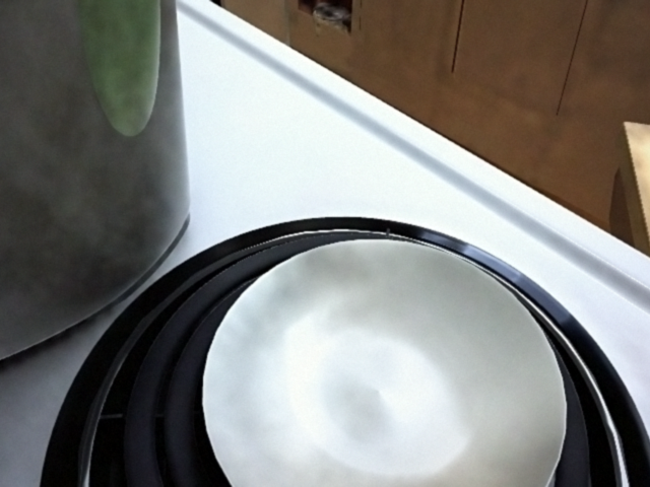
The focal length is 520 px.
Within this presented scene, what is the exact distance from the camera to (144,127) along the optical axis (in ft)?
0.550

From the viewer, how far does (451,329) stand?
0.571 feet

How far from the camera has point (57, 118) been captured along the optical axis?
0.139 m

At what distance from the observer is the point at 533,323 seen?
160 millimetres

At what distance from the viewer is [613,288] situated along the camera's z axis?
8.34 inches

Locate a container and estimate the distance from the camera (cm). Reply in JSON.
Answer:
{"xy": [123, 33], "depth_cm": 13.8}

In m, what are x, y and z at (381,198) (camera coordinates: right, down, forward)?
(0.027, -0.022, 0.251)

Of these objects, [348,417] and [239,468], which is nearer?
[239,468]

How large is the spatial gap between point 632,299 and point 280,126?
0.193 m

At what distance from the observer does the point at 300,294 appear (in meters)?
0.180

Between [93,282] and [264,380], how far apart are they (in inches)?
2.86

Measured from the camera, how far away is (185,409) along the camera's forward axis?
0.163 metres

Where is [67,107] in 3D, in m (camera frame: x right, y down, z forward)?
(-0.068, -0.036, 0.139)

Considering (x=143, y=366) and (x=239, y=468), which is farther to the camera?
(x=143, y=366)

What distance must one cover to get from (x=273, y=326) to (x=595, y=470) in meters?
0.114

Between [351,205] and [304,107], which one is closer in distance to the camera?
[351,205]

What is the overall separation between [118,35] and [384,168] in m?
0.156

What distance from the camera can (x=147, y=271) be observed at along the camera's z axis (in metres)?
0.215
